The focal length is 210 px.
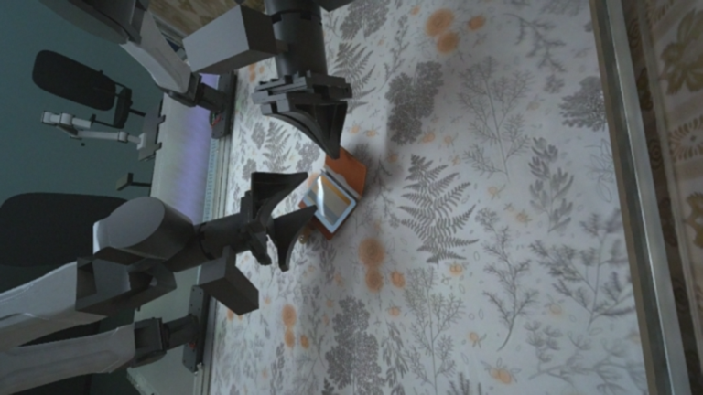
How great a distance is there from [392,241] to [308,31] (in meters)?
0.276

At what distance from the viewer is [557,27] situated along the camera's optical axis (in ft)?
0.809

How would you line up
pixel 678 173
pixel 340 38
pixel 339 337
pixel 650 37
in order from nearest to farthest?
pixel 678 173 < pixel 650 37 < pixel 339 337 < pixel 340 38

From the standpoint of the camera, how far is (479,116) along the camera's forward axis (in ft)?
0.915

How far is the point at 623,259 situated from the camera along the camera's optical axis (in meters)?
0.201

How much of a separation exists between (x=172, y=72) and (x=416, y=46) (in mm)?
471

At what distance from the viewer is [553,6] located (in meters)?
0.251

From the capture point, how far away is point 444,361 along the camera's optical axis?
267 mm

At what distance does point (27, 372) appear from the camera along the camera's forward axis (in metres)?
0.302

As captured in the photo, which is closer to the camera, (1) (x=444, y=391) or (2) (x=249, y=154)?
(1) (x=444, y=391)

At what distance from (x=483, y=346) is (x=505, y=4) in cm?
42.9

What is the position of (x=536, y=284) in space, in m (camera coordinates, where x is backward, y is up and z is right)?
(-0.231, -0.094, 0.200)

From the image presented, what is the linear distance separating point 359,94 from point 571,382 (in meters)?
0.454

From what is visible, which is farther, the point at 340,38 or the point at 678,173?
the point at 340,38

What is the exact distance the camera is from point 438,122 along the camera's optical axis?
30.6cm

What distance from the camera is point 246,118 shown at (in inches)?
22.58

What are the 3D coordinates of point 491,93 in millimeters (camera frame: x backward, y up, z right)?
(-275, 134, 179)
